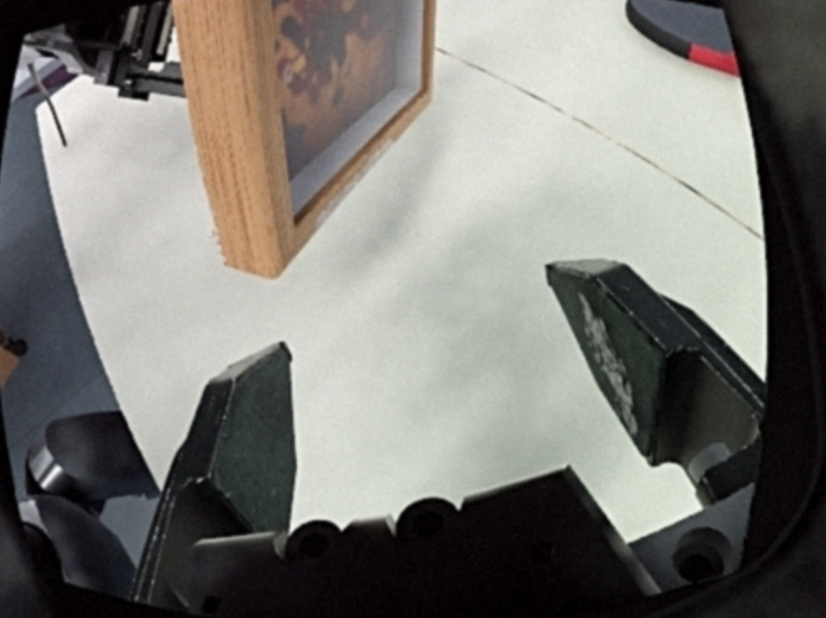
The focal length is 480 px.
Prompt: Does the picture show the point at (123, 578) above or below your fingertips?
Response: below

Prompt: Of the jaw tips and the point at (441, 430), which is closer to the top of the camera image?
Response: the jaw tips

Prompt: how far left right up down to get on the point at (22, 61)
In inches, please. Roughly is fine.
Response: 9 left and 3 up

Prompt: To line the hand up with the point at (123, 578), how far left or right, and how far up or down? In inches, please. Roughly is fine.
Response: 9 left and 12 down

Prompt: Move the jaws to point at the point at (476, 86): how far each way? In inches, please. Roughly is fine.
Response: 4 right and 1 up

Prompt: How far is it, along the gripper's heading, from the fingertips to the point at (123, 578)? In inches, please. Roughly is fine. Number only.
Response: 3

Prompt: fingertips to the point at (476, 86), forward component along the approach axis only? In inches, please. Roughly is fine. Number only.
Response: 13

